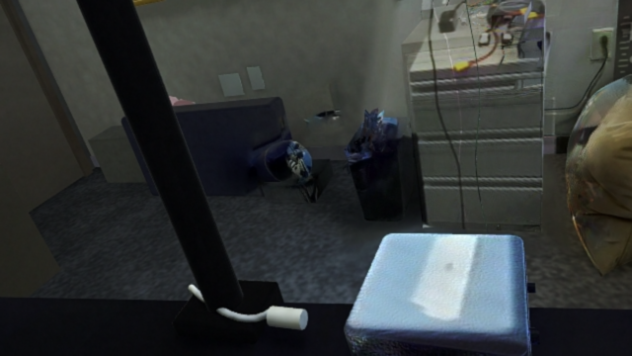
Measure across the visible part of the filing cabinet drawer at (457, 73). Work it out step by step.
True span ≈ 37.7 cm
Edge pixels: (407, 79), (541, 64)
Span in the image = √((541 - 407)² + (79 - 64)²) = 135 px
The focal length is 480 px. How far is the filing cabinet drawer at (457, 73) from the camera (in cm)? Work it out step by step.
Distance = focal length · true span / span in the image = 480 · 37.7 / 135 = 134.0 cm
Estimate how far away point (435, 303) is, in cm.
32.7
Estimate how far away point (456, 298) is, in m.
0.327
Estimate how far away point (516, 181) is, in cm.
152.9
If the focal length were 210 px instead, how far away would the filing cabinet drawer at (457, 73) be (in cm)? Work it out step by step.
Distance = focal length · true span / span in the image = 210 · 37.7 / 135 = 58.6 cm
